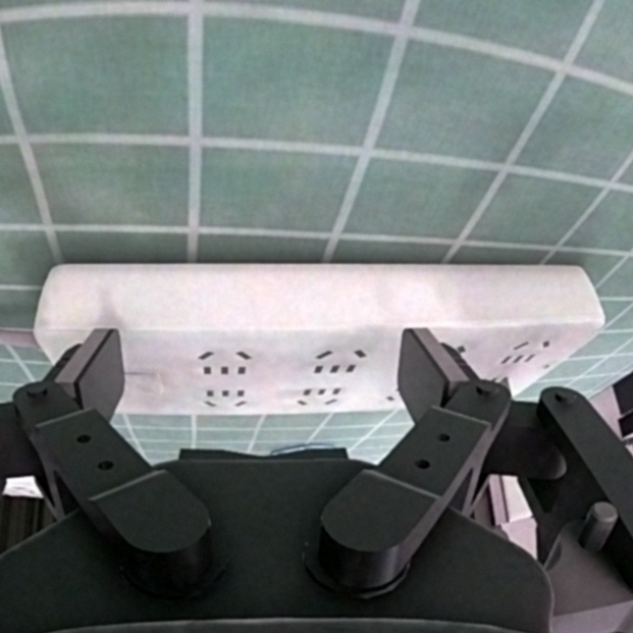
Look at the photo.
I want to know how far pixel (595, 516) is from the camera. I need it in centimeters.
7.0

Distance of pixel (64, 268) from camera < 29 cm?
yes

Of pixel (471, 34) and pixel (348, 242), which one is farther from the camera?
pixel (348, 242)

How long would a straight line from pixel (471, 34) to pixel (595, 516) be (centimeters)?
10.4

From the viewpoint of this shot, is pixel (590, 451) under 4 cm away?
no

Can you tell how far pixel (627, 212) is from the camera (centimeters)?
17.1

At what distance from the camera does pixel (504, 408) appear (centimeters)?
10.3

